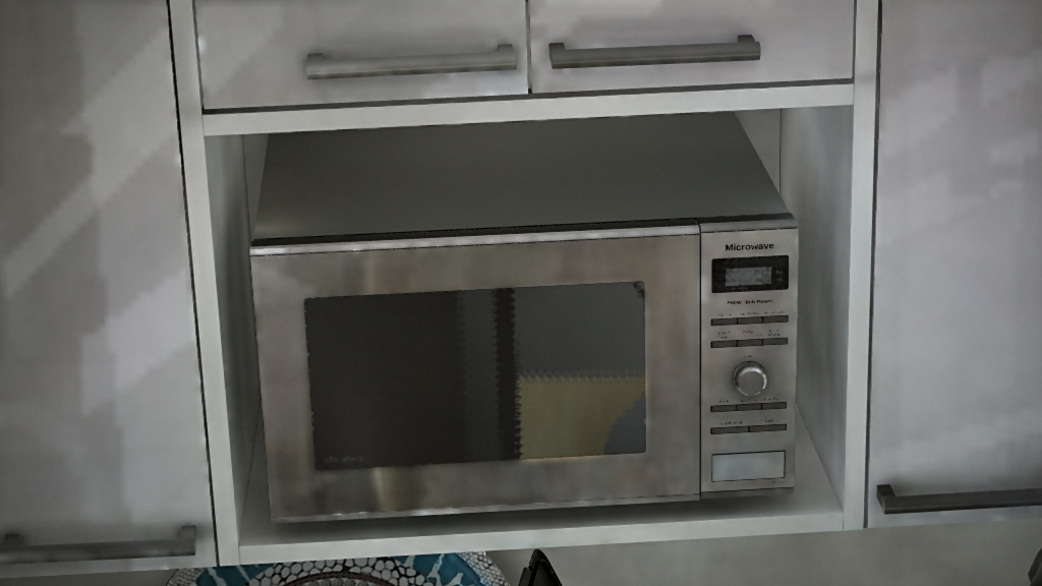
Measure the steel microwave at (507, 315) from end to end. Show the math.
Real size ~ 47.4 cm
Opposite edges: (255, 329), (797, 300)
Size in the image = sqrt((797 - 255)**2 + (329 - 300)**2) = 543 px
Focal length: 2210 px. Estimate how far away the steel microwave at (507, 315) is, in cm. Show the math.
Distance = focal length * real size / size in the image = 2210 * 47.4 / 543 = 192.9 cm
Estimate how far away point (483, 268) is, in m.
1.908
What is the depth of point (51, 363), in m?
1.907
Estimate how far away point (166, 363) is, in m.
1.914
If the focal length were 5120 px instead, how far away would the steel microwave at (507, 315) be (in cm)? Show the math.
Distance = focal length * real size / size in the image = 5120 * 47.4 / 543 = 446.9 cm
